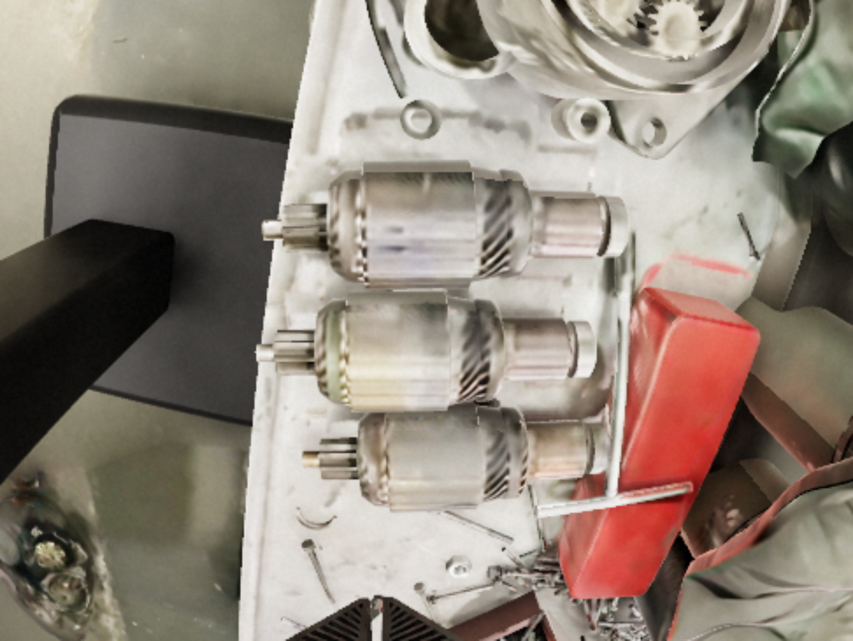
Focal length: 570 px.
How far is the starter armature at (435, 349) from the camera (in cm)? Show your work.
Actual span ≈ 16.2 cm
Endpoints: (256, 354), (596, 345)
Span in the image = √((596 - 256)² + (354 - 345)²) = 340 px
Distance from the camera = focal length · actual span / span in the image = 570 · 16.2 / 340 = 27.2 cm
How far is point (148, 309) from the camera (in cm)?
86.0
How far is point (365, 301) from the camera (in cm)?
25.6
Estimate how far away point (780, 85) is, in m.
0.189
